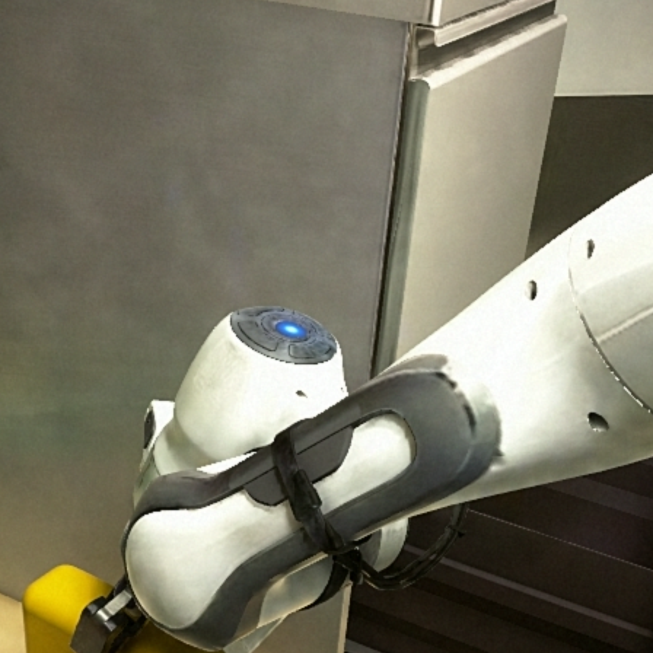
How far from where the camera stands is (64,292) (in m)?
0.896

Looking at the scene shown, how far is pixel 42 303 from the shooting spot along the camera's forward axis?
0.912 metres

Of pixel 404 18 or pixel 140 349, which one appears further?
pixel 140 349

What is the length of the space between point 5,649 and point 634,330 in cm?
82.6

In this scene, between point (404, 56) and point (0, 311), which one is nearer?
point (404, 56)

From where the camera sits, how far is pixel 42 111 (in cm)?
83.5

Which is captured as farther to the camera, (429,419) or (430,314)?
(430,314)

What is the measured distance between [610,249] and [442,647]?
1.890 feet

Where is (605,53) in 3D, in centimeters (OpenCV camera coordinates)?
(37.7, -36.9, 142.0)

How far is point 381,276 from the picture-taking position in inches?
29.79

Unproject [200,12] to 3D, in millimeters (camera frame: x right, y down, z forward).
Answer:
(-90, -224, 742)

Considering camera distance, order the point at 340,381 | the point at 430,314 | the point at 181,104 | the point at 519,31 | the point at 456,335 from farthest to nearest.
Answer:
the point at 519,31 → the point at 430,314 → the point at 181,104 → the point at 340,381 → the point at 456,335

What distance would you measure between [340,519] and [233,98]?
38.5 centimetres

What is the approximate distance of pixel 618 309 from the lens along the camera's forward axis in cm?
41.4

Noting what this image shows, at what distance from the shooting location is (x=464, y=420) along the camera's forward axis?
17.32 inches

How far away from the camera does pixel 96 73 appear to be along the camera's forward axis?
79.9 centimetres

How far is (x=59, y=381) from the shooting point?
0.939 metres

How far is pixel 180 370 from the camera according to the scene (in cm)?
87.1

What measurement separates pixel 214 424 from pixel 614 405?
0.278 metres

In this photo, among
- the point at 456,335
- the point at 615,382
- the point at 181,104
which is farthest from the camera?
the point at 181,104

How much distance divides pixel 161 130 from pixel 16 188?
6.49 inches

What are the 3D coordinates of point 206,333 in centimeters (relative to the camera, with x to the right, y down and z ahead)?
(-9.9, 0.5, 84.4)

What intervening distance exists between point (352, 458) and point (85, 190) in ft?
1.516
